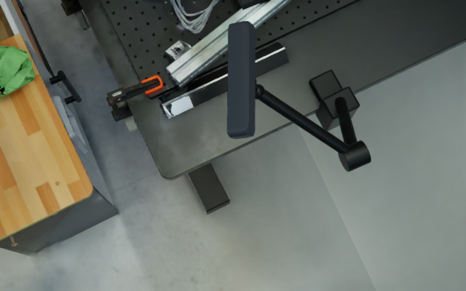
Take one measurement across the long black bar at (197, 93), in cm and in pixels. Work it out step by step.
Real size ≈ 4.5 cm
Edges: (192, 82), (202, 103)
Size in pixels = √((202 - 192)² + (103 - 82)²) = 23 px
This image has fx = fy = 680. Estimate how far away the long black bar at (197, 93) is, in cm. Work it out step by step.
Distance from the camera = focal length · real size / size in pixels = 680 · 4.5 / 23 = 133.0 cm
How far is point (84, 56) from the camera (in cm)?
207.4
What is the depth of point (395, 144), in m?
2.03
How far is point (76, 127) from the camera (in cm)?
169.3
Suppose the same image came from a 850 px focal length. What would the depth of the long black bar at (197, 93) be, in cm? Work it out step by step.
Distance from the camera = focal length · real size / size in pixels = 850 · 4.5 / 23 = 166.3 cm
